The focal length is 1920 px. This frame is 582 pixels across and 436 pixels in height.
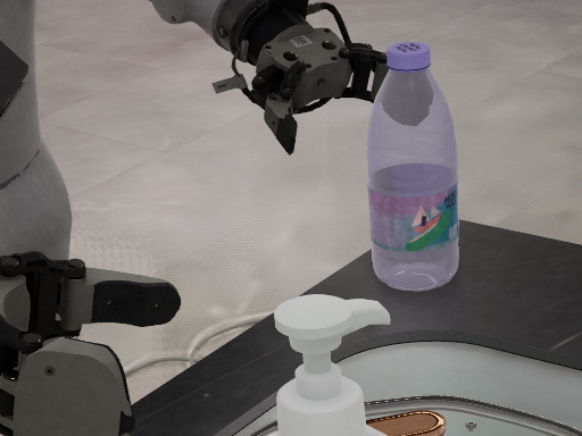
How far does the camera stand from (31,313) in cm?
85.8

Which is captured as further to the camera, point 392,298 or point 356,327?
point 392,298

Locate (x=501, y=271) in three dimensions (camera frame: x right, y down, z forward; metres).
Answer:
(0.171, 0.044, 1.554)

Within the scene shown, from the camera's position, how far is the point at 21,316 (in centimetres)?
84.6

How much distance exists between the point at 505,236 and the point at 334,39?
0.724 ft

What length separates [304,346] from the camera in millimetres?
807

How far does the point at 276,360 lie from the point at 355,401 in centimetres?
61.9

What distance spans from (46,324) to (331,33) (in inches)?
31.64

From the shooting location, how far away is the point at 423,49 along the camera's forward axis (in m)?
1.473

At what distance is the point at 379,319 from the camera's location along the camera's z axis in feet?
2.684

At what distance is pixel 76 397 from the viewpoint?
77.4 centimetres

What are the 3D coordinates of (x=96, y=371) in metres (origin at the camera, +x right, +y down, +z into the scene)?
(-0.078, 0.062, 0.769)

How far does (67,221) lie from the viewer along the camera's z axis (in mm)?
1474

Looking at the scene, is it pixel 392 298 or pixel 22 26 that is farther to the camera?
pixel 392 298

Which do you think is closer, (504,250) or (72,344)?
(72,344)

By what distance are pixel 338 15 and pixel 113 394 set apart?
3.110 feet

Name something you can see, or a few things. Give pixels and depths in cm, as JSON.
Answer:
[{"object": "purple water bottle", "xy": [402, 123], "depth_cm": 147.2}]

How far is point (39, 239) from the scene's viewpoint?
56.52 inches
